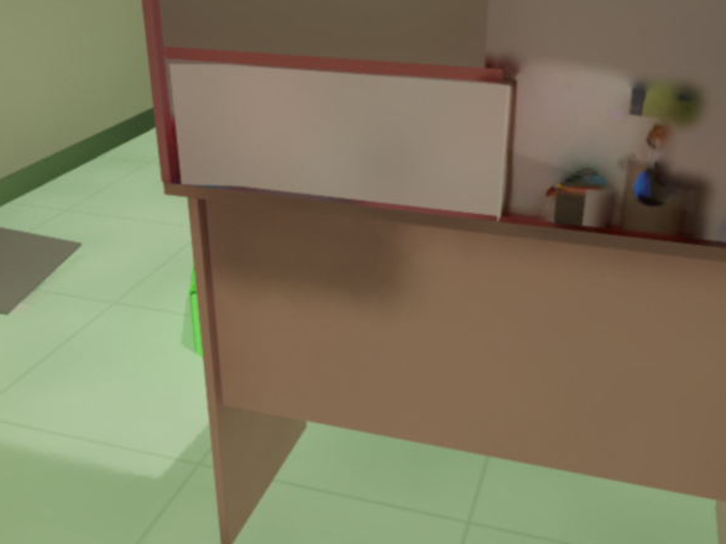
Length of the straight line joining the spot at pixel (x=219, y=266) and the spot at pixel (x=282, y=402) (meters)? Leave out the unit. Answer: 0.26
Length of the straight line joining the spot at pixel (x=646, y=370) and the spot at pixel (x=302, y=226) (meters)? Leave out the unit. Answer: 0.55
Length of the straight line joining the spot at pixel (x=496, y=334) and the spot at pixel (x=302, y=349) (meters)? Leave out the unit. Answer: 0.33
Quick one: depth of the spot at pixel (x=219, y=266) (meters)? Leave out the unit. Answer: 1.37
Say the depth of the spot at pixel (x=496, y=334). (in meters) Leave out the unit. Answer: 1.26
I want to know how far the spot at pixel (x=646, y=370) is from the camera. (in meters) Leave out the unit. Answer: 1.21
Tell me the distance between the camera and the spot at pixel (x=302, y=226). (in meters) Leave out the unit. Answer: 1.29
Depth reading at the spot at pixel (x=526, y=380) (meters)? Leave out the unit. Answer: 1.28
